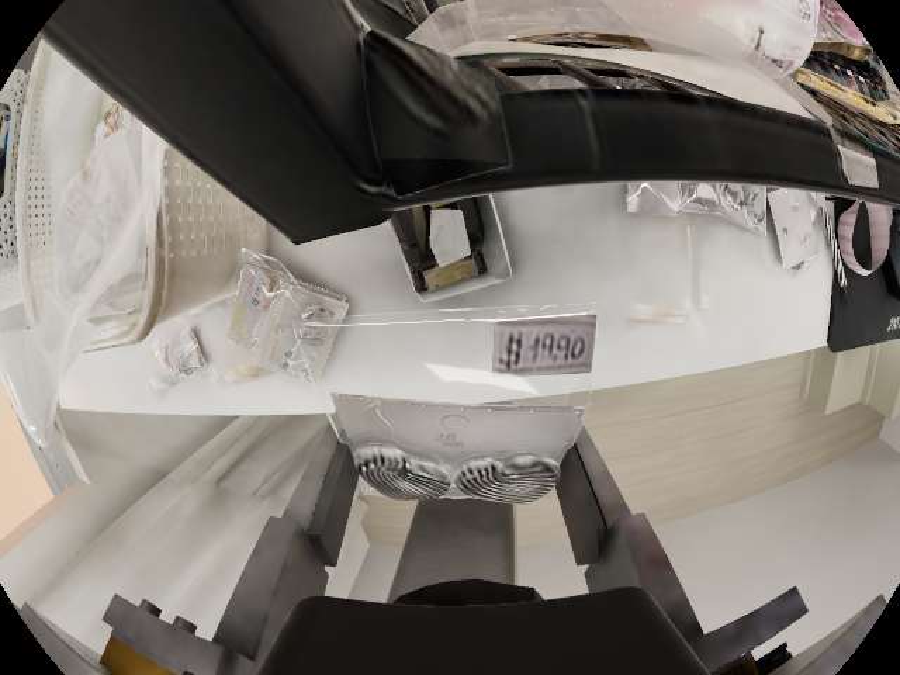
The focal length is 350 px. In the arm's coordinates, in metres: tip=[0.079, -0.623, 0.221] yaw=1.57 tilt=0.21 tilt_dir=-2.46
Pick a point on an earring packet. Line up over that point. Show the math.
Earring packet: pixel (248, 300)
Spot straight below the gripper: (479, 325)
Gap right in the picture: about -0.143 m
Gap up in the picture: about 0.021 m
Picture right, in the arm's axes = (cos(yaw), sin(yaw)) = (cos(1.57), sin(1.57)) = (0.001, 1.000)
Picture up, in the arm's axes = (-sin(yaw), cos(yaw)) = (-1.000, 0.001)
Move = gap right * picture right + gap up * picture up = -0.143 * (0.001, 1.000) + 0.021 * (-1.000, 0.001) = (-0.021, -0.143) m
Target = tip + move = (0.079, -0.623) + (-0.021, -0.143) = (0.058, -0.766) m
Distance to move = sqrt((-0.021)^2 + (-0.143)^2) = 0.145 m
Already lined up (within 0.02 m)? 0.145 >= 0.02, so no
